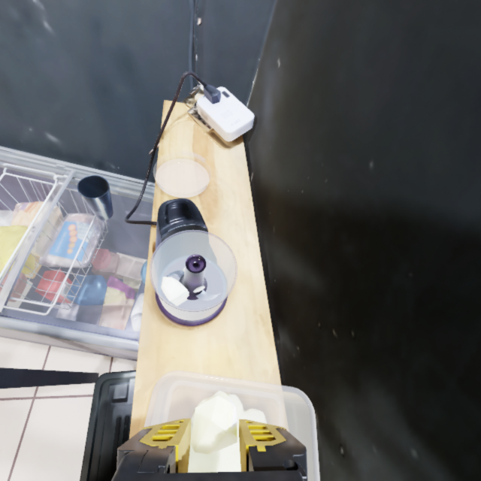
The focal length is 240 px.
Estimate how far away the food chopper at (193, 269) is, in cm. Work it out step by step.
Actual size ≈ 16.4 cm
Endpoints: (193, 202), (193, 328)
Size in the image = 328 − 202 = 126 px
Depth = focal length × actual size / size in the image = 240 × 16.4 / 126 = 31.2 cm
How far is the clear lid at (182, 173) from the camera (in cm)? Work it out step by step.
Actual size ≈ 11.1 cm
Endpoints: (153, 173), (211, 173)
Size in the image = 211 − 153 = 58 px
Depth = focal length × actual size / size in the image = 240 × 11.1 / 58 = 45.9 cm
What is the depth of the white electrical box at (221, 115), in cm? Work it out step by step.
Actual size ≈ 8.1 cm
Endpoints: (211, 126), (238, 99)
Size in the image = √((238 − 211)² + (126 − 99)²) = 38 px
Depth = focal length × actual size / size in the image = 240 × 8.1 / 38 = 51.2 cm
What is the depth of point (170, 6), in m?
0.467
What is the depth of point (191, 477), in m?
0.085
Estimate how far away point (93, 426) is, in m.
0.848
